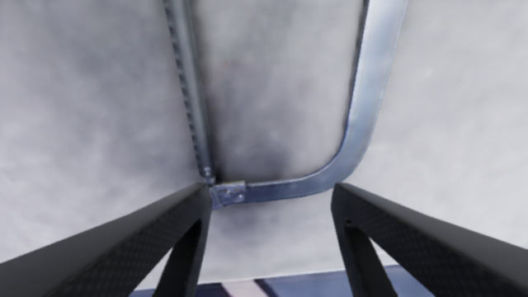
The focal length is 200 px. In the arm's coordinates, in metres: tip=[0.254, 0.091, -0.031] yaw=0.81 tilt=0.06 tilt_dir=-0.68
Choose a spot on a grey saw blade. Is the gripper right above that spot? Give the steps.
Grey saw blade: pixel (191, 80)
Going straight down, the gripper lands at: (268, 145)
Offset right in the picture ≈ -0.037 m
Offset up in the picture ≈ 0.039 m
Picture right, in the arm's axes = (cos(yaw), sin(yaw)) = (cos(0.81), sin(0.81)) = (0.689, 0.724)
Picture up, in the arm's axes = (-sin(yaw), cos(yaw)) = (-0.724, 0.689)
Move = offset right · picture right + offset up · picture up = -0.037 · (0.689, 0.724) + 0.039 · (-0.724, 0.689) = (-0.054, 0.000) m
Goal = tip + move = (0.254, 0.091) + (-0.054, 0.000) = (0.200, 0.091) m
Length of the move = √((-0.054)² + 0.000²) = 0.054 m
Lined up (within 0.02 m)? 0.054 ≥ 0.02, so no
